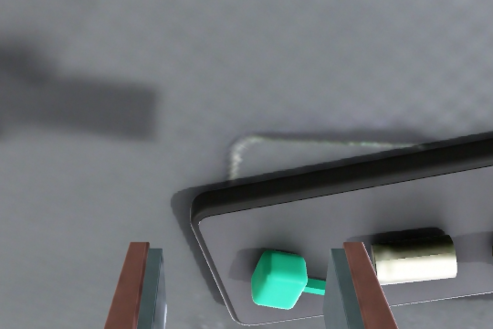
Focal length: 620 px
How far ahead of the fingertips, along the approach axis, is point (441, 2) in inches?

2.2 inches ahead.

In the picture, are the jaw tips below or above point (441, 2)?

In the picture, the jaw tips are below point (441, 2).

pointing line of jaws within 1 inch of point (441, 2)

no

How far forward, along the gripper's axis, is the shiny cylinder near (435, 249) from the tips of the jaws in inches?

2.0 inches along the approach axis.

